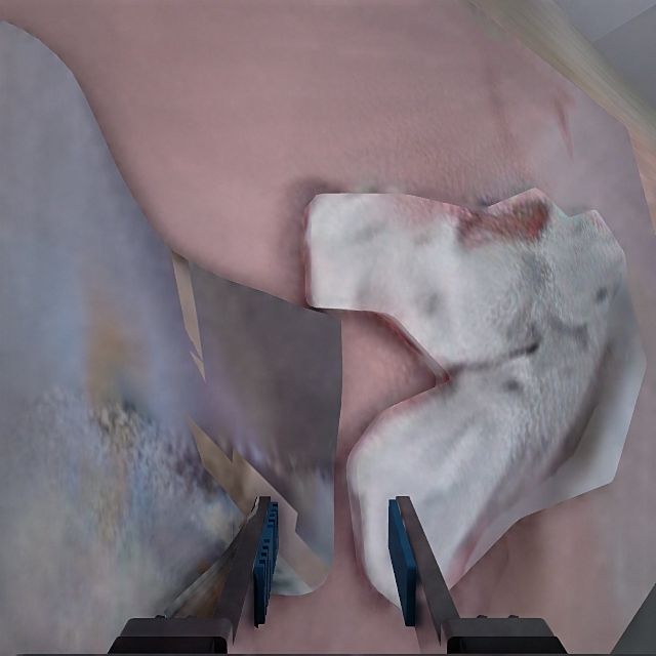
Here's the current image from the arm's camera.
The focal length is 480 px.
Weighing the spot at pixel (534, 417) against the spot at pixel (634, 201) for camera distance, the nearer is the spot at pixel (534, 417).
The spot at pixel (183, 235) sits twenty-two centimetres from the camera.
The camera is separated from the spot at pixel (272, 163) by twenty-seven centimetres.
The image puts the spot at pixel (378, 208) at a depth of thirty centimetres.
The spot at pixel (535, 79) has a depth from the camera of fifty-nine centimetres.
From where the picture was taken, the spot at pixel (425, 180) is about thirty-seven centimetres away.
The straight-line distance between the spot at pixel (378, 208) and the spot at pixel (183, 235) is thirteen centimetres.
